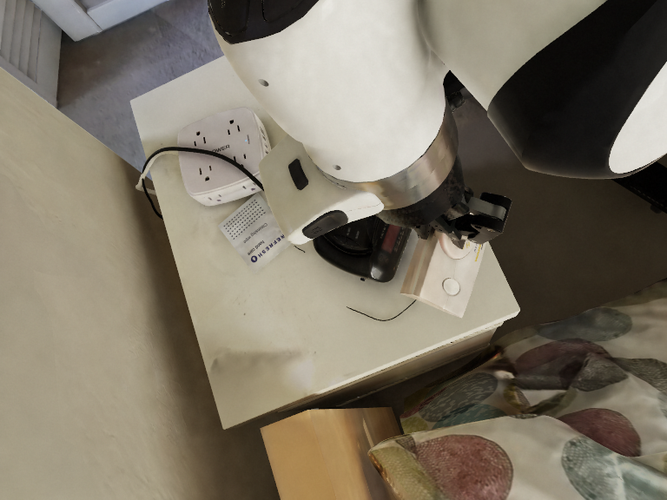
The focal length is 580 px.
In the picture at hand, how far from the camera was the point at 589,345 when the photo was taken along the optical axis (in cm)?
91.1

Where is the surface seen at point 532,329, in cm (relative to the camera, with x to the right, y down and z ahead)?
(35.6, 14.2, 103.3)

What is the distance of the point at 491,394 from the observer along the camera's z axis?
819 millimetres

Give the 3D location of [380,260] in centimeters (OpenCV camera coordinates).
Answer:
(5.1, 1.2, 62.5)

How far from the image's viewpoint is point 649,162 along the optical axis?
24.1 centimetres

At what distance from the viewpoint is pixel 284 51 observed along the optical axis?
0.225 metres

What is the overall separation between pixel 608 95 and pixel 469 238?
27.7cm

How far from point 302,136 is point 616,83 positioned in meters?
0.142

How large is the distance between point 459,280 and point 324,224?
0.218 metres

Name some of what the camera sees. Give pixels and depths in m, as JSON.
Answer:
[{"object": "small white packet", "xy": [247, 236], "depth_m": 0.702}]

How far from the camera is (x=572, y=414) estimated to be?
77.6cm

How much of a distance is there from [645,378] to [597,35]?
2.557 ft

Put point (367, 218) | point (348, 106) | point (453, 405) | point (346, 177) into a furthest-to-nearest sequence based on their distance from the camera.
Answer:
point (453, 405)
point (367, 218)
point (346, 177)
point (348, 106)

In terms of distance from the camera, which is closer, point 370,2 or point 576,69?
point 576,69

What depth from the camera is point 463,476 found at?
632 millimetres

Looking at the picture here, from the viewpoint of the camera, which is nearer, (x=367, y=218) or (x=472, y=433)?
(x=367, y=218)

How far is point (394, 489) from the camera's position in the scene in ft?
2.098

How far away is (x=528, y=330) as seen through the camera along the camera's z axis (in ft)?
3.404
